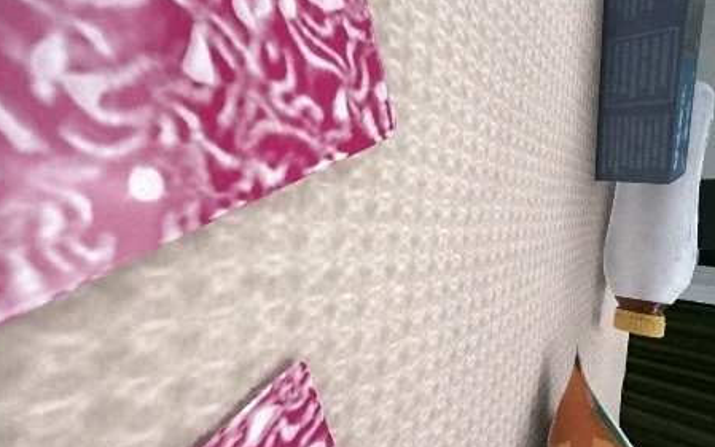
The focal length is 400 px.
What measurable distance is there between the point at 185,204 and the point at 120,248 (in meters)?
0.010

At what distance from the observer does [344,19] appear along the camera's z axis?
75mm

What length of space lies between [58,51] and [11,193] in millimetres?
16

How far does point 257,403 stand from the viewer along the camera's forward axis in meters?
0.066

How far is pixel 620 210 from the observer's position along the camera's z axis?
15.02 inches

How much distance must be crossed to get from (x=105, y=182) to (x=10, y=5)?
0.76 inches

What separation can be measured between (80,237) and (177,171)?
15 millimetres

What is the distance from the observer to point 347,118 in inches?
3.01

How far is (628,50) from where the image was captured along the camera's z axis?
295 mm

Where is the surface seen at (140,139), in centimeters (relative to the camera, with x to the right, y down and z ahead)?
(-2.8, -1.1, 4.6)

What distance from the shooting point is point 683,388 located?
2.404 ft

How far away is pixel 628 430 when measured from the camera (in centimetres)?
70.8

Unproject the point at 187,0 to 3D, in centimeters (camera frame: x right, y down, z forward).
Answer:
(-2.4, -3.0, 5.1)

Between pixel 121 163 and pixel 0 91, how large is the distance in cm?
1.3

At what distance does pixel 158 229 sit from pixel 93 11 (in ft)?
0.086

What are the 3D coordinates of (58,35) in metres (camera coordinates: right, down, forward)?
(-0.033, -0.020, 0.039)

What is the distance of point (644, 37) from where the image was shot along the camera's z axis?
11.35 inches

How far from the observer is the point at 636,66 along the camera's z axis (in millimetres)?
294
